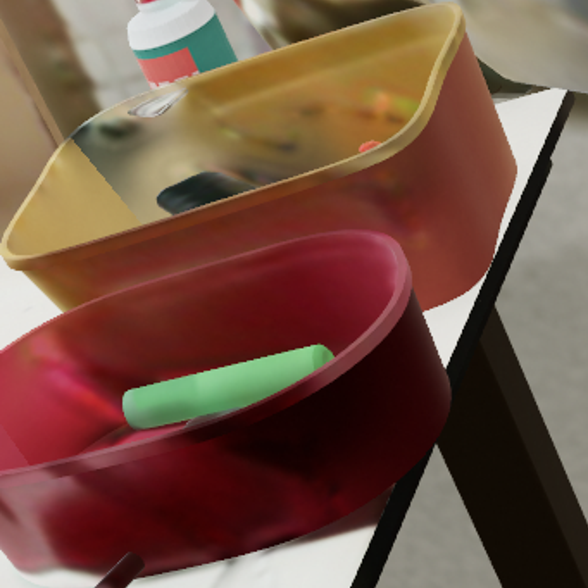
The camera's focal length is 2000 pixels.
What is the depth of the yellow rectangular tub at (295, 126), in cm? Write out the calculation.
Physical size ≈ 19.8 cm
Opposite edges: (30, 280), (505, 131)
Size in pixels = √((505 - 30)² + (280 - 131)²) = 498 px
Distance = focal length × physical size / size in pixels = 2000 × 19.8 / 498 = 79.5 cm
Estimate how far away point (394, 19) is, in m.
0.85
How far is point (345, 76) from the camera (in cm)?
86.1
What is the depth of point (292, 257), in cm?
73.6
